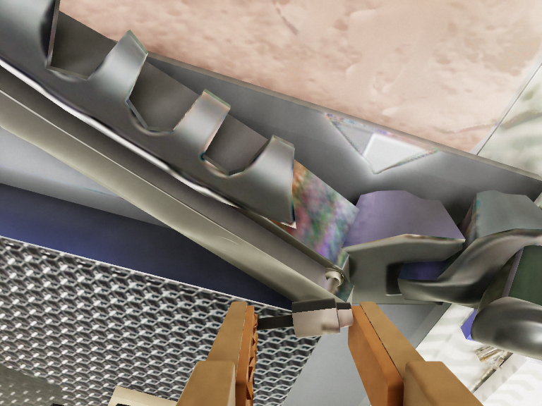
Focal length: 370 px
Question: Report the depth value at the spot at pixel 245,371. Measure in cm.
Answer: 7.2cm

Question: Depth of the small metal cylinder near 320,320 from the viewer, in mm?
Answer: 96mm

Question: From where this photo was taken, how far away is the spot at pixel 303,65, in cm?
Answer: 16.2cm

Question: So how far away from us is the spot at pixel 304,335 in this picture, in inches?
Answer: 3.8in

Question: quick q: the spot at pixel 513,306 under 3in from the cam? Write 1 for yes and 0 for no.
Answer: 0

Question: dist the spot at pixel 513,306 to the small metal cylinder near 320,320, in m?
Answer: 0.069m

